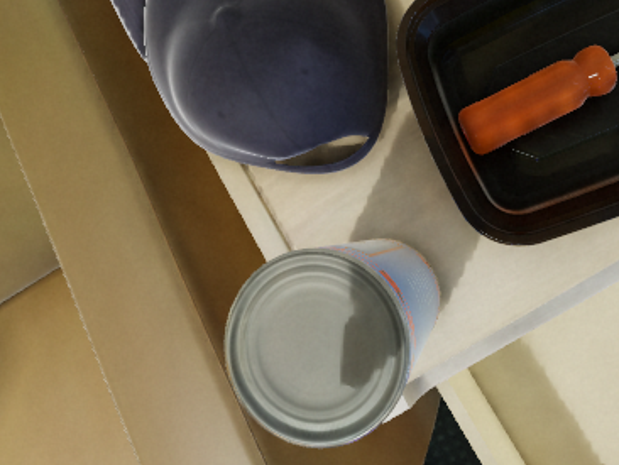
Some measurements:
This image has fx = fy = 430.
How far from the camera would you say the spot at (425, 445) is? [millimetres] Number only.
618
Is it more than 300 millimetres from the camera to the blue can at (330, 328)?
no
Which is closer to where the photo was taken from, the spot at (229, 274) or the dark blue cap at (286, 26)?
dark blue cap at (286, 26)
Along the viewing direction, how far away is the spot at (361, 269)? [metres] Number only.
0.161
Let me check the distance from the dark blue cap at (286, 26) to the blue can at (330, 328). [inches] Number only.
5.9
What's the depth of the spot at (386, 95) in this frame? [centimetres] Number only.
26.2
